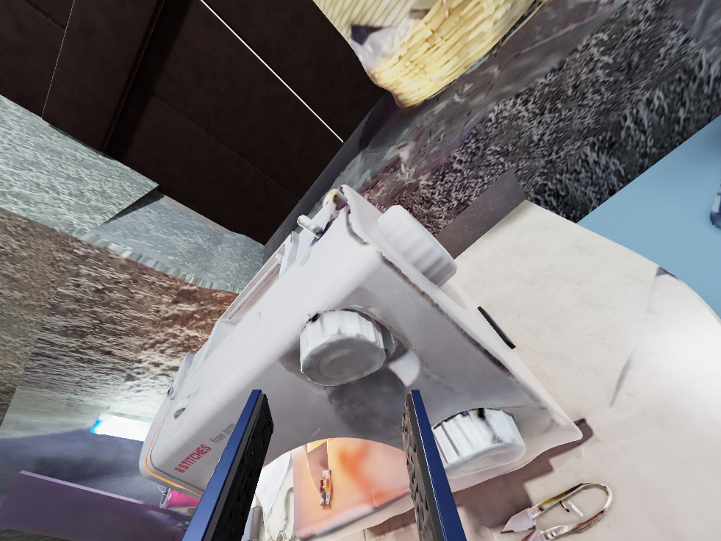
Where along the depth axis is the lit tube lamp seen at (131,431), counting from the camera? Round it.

18 inches.

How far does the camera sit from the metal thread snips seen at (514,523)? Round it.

9 inches.

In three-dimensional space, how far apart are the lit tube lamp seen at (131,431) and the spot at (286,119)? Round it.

26 inches.

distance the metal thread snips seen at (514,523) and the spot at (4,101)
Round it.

32 inches.

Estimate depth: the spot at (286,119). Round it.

17 inches.

